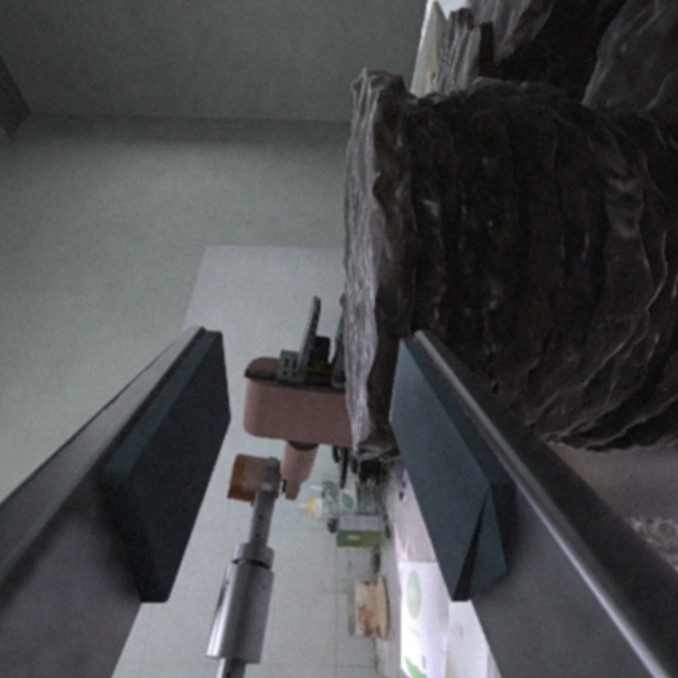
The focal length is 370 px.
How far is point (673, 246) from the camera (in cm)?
14.7
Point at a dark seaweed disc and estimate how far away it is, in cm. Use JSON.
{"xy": [375, 337], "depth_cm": 12.9}
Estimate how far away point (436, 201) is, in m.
0.130
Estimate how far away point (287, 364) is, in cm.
36.1
